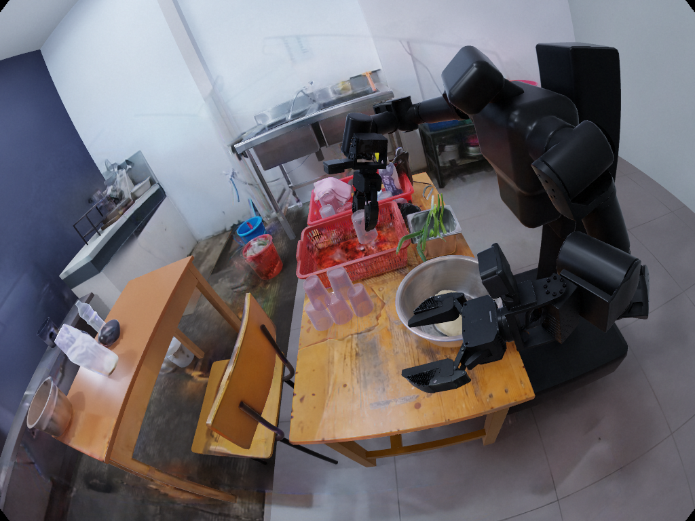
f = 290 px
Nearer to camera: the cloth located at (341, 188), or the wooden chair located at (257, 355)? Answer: wooden chair
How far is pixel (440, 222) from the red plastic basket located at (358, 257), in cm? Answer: 32.8
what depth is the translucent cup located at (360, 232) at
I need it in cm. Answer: 86.9
